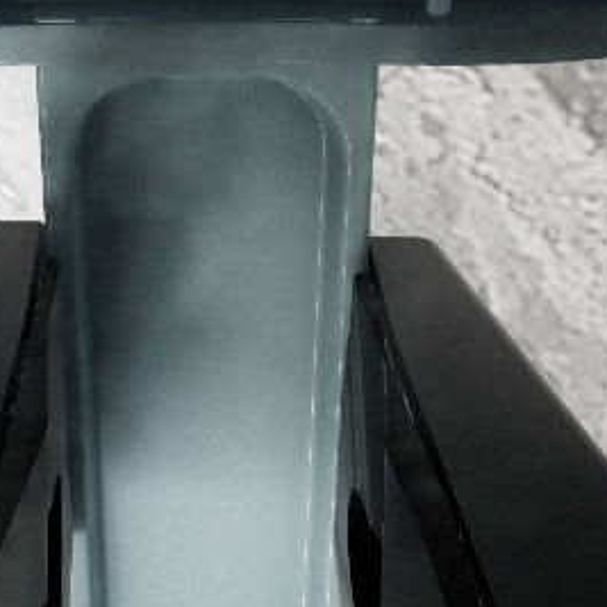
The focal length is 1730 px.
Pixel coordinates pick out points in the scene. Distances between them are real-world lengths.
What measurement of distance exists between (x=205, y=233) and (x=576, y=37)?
0.02 meters

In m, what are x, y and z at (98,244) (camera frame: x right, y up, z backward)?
(-0.011, 0.003, -0.096)

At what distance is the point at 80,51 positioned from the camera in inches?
3.39

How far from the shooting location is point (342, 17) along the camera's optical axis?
8.6cm

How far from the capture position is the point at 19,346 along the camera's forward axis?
8.2 cm

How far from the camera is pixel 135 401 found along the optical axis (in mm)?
102

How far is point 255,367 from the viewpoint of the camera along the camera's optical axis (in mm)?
101

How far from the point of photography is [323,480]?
0.340 feet

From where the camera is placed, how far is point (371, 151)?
91 mm

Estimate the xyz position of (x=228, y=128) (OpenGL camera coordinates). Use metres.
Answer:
(-0.004, 0.009, -0.092)

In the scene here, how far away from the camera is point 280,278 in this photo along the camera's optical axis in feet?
0.32

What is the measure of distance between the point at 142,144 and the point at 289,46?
0.01 m

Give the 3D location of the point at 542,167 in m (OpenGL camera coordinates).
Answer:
(0.031, 0.018, -0.229)

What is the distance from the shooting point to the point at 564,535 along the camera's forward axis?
0.07 meters
